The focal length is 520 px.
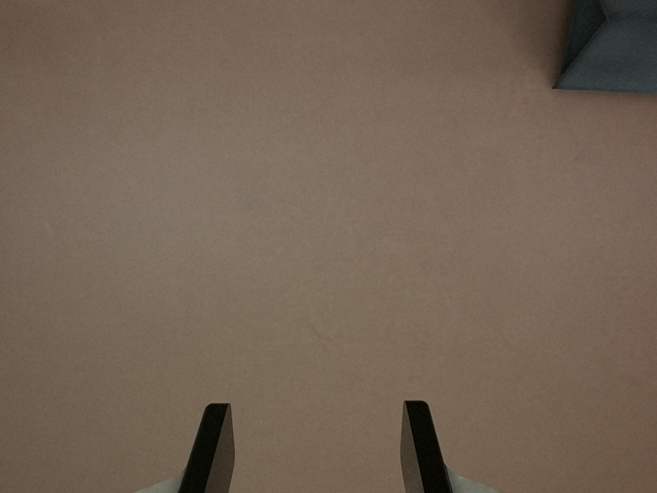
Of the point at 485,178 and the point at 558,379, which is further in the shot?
the point at 558,379

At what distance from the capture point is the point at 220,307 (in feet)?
1.44

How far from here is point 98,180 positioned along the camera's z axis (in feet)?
1.33

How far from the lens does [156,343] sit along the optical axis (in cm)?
45.5

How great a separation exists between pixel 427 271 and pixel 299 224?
4.31 inches

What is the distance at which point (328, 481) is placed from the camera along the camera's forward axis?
50.2 centimetres

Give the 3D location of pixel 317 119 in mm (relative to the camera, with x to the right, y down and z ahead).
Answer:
(-8, -93, 380)

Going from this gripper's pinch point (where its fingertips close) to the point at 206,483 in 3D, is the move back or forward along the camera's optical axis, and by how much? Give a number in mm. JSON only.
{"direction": "back", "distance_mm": 33}

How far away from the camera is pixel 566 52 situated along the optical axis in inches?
13.71

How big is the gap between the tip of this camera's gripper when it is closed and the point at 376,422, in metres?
0.35

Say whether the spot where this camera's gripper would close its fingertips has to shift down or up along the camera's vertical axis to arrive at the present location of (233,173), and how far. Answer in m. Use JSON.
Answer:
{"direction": "up", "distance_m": 0.105}

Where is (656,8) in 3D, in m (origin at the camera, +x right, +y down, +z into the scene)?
(0.180, -0.131, 0.285)

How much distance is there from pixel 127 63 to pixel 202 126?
6.6cm

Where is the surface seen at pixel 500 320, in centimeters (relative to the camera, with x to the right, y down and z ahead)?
(14.2, 6.1, 43.2)

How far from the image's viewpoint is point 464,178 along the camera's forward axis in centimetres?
39.1

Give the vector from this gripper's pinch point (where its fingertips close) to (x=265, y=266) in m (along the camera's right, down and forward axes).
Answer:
(-0.048, -0.033, 0.278)

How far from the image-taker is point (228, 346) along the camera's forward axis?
453mm

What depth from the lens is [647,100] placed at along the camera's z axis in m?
0.36

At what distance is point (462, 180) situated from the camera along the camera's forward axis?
39.1 centimetres

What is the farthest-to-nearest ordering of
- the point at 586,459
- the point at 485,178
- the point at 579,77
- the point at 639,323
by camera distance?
the point at 586,459 → the point at 639,323 → the point at 485,178 → the point at 579,77

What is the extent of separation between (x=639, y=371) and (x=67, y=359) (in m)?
0.50

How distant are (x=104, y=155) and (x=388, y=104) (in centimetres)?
21.8

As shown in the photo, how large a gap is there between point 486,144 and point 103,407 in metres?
0.41

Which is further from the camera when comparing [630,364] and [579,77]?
[630,364]

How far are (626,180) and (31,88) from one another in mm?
444

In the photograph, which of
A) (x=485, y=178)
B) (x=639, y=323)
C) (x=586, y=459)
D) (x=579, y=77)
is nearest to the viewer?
(x=579, y=77)

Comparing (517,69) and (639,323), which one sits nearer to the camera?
(517,69)
